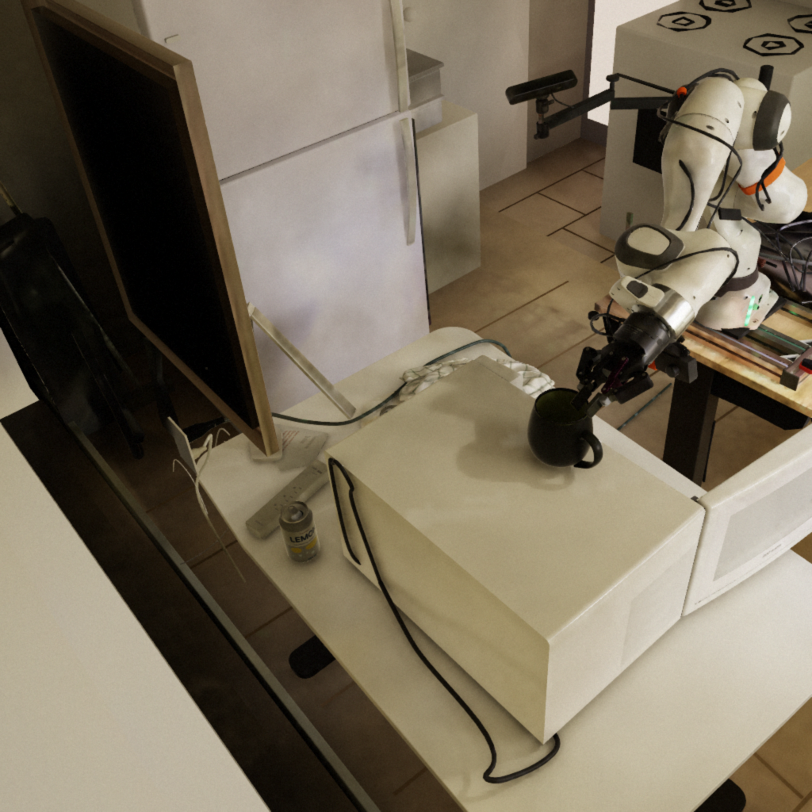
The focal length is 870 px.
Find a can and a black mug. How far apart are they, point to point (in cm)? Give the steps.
Can: at (307, 541), depth ≈ 166.5 cm
Black mug: at (553, 427), depth ≈ 134.7 cm
Offset in the image plane ≈ 47.6 cm
Depth offset = 166.5 − 134.7 = 31.8 cm
Total distance = √(offset in the image plane² + depth offset²) = √(47.6² + 31.8²) = 57.2 cm
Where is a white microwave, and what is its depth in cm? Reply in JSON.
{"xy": [561, 610], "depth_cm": 122.0}
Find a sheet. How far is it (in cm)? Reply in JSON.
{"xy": [305, 444], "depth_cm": 195.4}
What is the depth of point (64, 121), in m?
1.296
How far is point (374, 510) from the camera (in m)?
1.450
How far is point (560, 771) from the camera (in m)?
1.364
